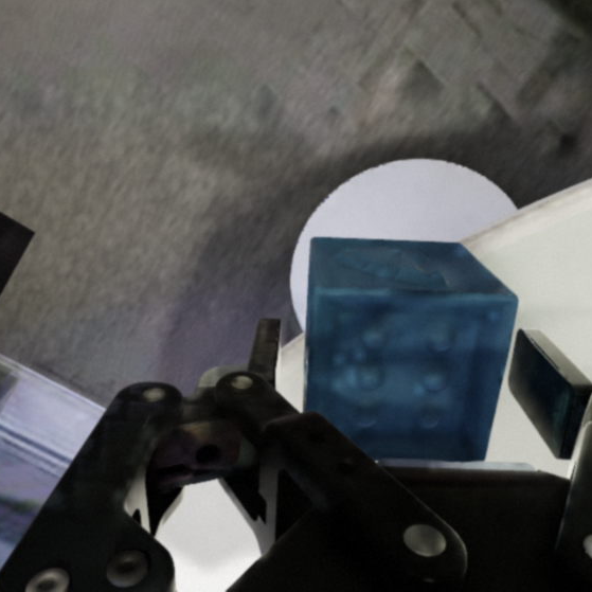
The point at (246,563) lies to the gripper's left.
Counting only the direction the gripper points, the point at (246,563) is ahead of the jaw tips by twenty-five millimetres.
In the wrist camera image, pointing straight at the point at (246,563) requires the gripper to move down.
